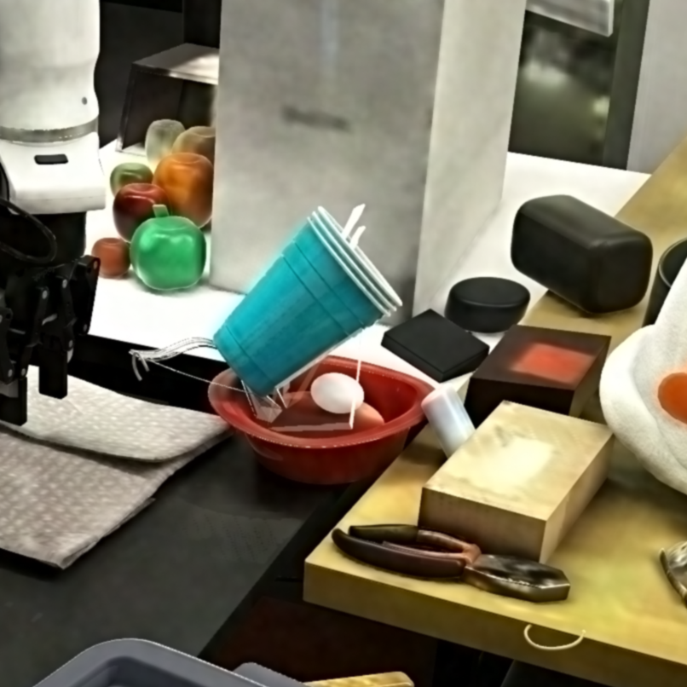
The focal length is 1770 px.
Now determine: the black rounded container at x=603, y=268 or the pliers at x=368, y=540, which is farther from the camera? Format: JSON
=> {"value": "black rounded container"}
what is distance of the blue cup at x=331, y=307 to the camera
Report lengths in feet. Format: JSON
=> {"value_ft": 4.2}
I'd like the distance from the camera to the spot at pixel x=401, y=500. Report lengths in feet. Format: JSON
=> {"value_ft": 4.1}
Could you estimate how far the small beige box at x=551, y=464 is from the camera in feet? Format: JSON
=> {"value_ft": 4.0}
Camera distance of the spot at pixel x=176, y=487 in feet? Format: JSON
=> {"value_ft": 4.2}
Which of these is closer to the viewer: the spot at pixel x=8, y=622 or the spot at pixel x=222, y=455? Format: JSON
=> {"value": "spot at pixel x=8, y=622"}
